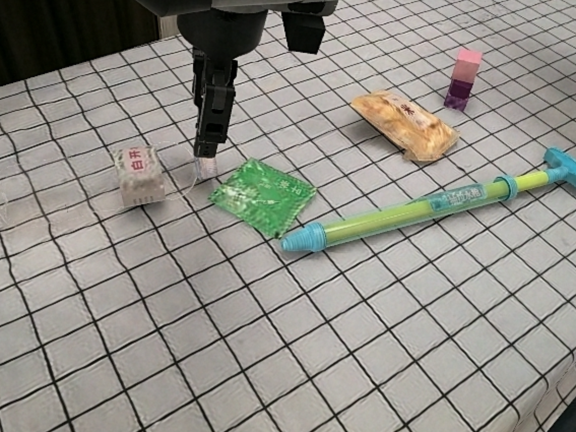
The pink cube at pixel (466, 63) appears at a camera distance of 70.8 centimetres.
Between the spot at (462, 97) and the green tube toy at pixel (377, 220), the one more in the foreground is the green tube toy at pixel (377, 220).
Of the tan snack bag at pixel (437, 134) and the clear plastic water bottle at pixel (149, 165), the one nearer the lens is the clear plastic water bottle.
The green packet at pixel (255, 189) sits 59.6 centimetres from the camera.
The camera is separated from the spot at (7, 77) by 98.0 centimetres.
